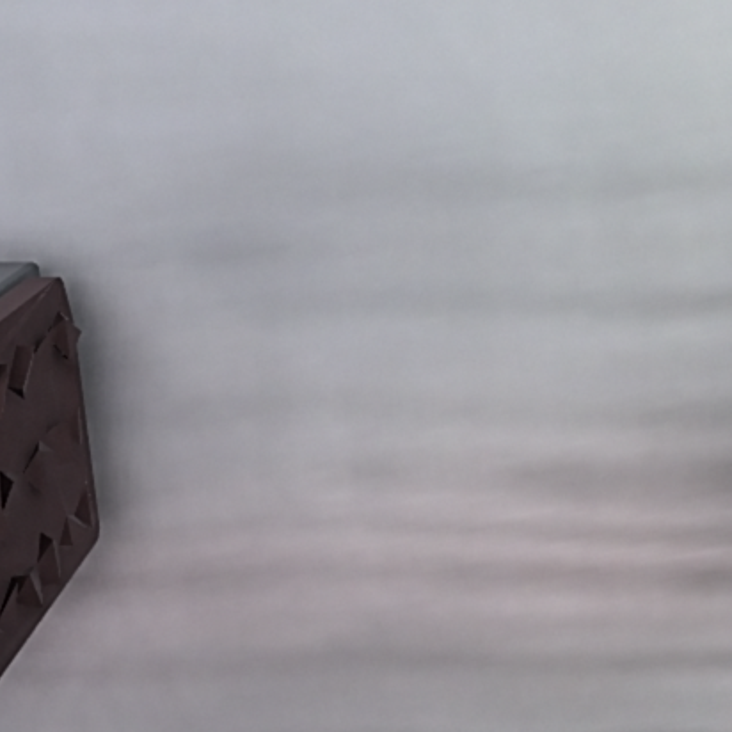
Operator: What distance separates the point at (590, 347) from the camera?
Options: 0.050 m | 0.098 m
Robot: 0.098 m
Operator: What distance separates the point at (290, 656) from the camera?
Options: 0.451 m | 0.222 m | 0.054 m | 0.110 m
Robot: 0.110 m
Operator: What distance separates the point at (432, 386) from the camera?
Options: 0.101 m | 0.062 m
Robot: 0.101 m
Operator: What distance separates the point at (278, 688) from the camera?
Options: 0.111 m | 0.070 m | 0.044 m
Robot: 0.111 m
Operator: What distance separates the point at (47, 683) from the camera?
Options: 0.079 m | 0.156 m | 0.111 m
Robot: 0.111 m
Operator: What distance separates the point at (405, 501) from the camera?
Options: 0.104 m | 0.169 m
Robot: 0.104 m
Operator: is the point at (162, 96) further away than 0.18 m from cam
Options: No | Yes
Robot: No
